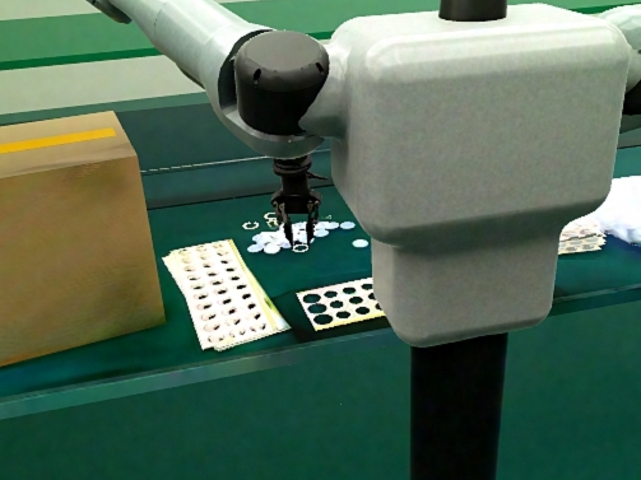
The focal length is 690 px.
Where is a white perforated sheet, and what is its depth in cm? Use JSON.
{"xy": [264, 320], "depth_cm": 114.6}
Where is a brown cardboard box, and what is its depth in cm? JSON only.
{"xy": [43, 256], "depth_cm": 103.2}
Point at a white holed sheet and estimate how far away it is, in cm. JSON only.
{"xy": [344, 307], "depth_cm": 118.2}
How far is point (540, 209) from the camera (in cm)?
76.1
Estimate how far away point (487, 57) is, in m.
0.68
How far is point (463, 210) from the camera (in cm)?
73.4
